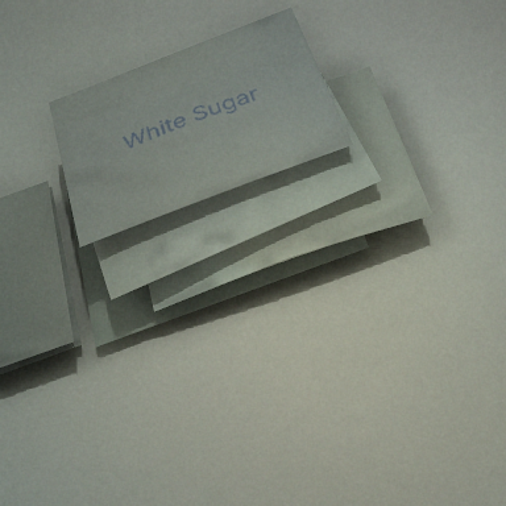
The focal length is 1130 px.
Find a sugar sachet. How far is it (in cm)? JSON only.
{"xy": [273, 120], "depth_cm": 25.6}
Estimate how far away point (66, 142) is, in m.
0.267
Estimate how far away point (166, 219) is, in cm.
25.2
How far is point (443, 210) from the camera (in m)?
0.254
